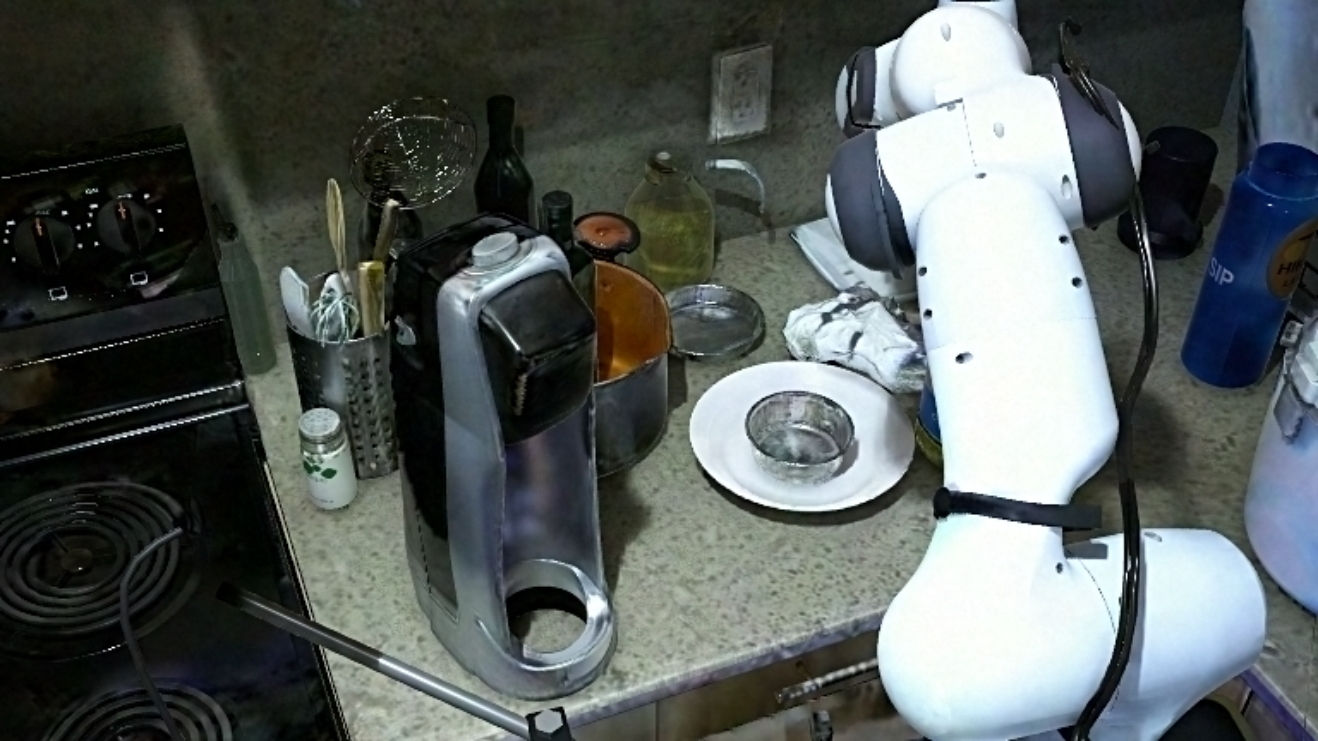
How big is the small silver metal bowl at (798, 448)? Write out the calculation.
Physical size ≈ 11.2 cm
Edge pixels: (748, 437), (854, 437)
Size in the image = 854 - 748 = 106 px
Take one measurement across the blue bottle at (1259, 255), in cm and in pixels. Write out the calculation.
Physical size ≈ 27.6 cm
Edge pixels: (1218, 387), (1294, 144)
Size in the image = √((1294 - 1218)² + (387 - 144)²) = 255 px
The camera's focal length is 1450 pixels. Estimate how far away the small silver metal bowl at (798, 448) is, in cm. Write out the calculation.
Distance from the camera = focal length · physical size / size in the image = 1450 · 11.2 / 106 = 153.2 cm
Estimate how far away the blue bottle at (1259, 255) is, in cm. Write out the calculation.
Distance from the camera = focal length · physical size / size in the image = 1450 · 27.6 / 255 = 156.9 cm
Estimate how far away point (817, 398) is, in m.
1.520
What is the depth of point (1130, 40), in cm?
189.4
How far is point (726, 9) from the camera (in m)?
1.622
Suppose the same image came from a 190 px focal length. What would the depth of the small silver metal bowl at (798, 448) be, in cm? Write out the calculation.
Distance from the camera = focal length · physical size / size in the image = 190 · 11.2 / 106 = 20.1 cm
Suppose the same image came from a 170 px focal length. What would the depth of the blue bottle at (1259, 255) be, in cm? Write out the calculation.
Distance from the camera = focal length · physical size / size in the image = 170 · 27.6 / 255 = 18.4 cm
